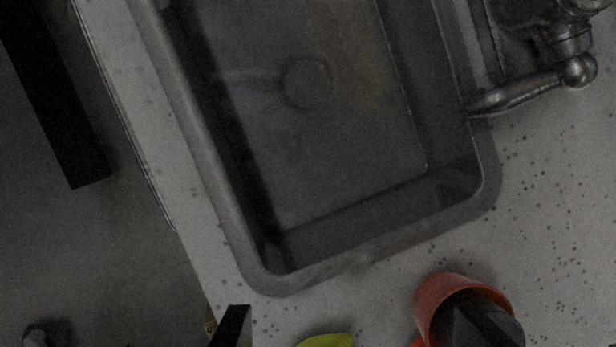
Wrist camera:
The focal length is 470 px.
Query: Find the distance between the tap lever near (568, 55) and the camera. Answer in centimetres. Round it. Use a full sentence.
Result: The camera is separated from the tap lever near (568, 55) by 26 centimeters.
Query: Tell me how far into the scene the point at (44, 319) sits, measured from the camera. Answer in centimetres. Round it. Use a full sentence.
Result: The point at (44, 319) is at a depth of 83 centimeters.
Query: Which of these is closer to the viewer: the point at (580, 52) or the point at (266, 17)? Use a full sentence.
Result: Comparing the point at (580, 52) and the point at (266, 17), the smaller distance from the camera belongs to the point at (580, 52).
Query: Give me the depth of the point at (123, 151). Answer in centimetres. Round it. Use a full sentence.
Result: From the lens, the point at (123, 151) is about 82 centimeters away.
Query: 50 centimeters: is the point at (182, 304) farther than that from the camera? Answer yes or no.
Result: yes
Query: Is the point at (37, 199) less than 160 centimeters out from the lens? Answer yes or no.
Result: yes
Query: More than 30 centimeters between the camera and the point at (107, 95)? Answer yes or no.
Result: yes
